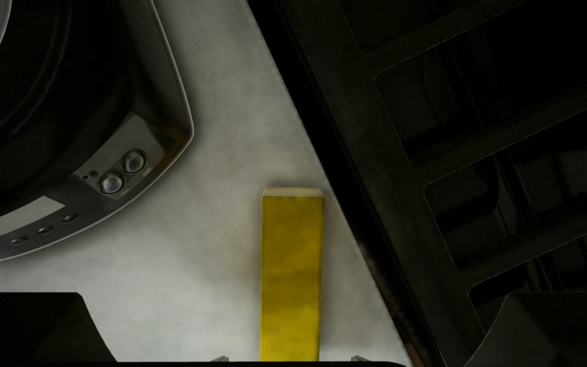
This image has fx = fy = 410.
- vertical offset of the yellow block at (298, 215) from the tool axis in the gripper's own frame? (in metres)
- 0.036 meters up.
- how much sideways and how much vertical for the gripper to target the surface at (53, 163)
(in metres)
- 0.090 meters left and 0.066 meters up, then it's aligned.
- how far away is the yellow block at (298, 215) from the camera in this shot
(in metres)
- Around 0.181 meters.
- Gripper-to-surface at (310, 218) alignment offset, please. (in metres)
- Move 0.009 meters right and 0.035 meters up.
- What left-right shift would put the TCP in line with the yellow block at (298, 215)? (in metres)
- 0.004 meters right, approximately.
